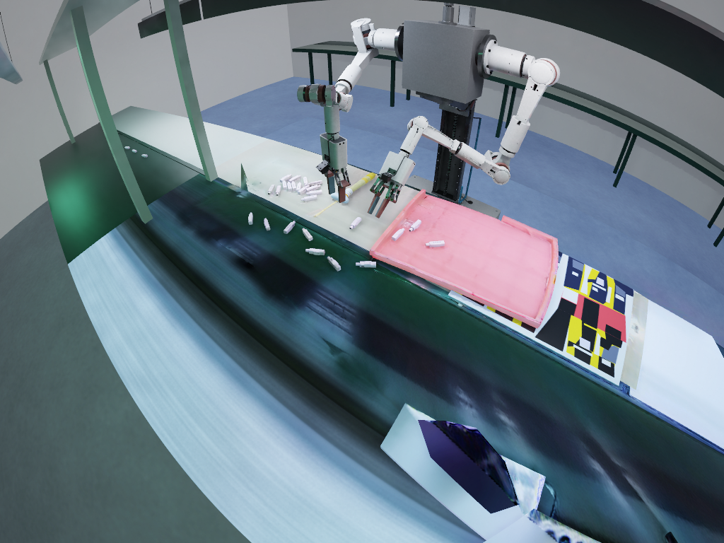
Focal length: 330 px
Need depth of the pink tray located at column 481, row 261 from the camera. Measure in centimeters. 90.9 cm.
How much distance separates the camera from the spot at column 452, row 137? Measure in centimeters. 140.8 cm.
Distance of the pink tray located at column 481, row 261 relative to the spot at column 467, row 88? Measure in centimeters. 60.6 cm.
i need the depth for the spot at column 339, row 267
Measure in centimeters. 91.0 cm.
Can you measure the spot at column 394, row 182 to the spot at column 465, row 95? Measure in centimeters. 43.0 cm.
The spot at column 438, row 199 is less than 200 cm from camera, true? Yes.
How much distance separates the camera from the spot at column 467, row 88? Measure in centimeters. 98.3 cm.
